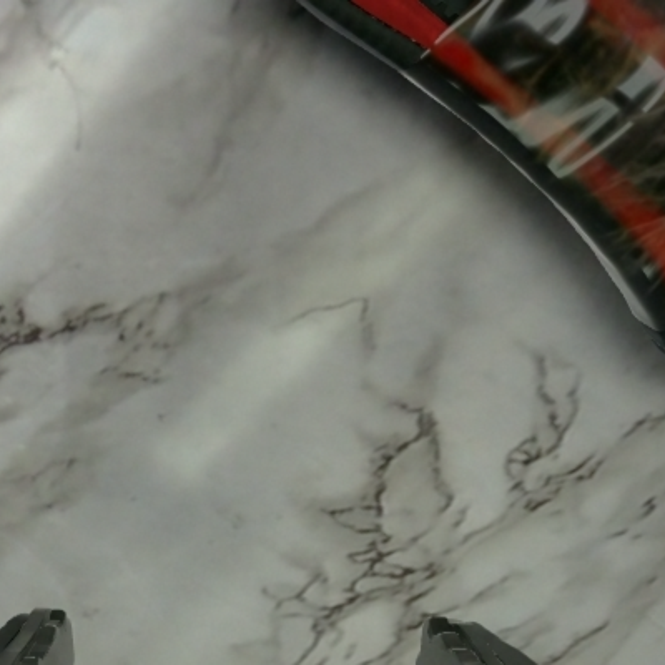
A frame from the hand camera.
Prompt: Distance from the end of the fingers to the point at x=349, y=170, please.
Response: 3.0 inches

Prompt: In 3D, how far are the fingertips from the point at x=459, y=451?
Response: 2.6 inches

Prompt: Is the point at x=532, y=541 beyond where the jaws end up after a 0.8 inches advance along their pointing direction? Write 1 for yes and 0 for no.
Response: 1

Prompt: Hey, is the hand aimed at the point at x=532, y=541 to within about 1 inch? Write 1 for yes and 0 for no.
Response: 0

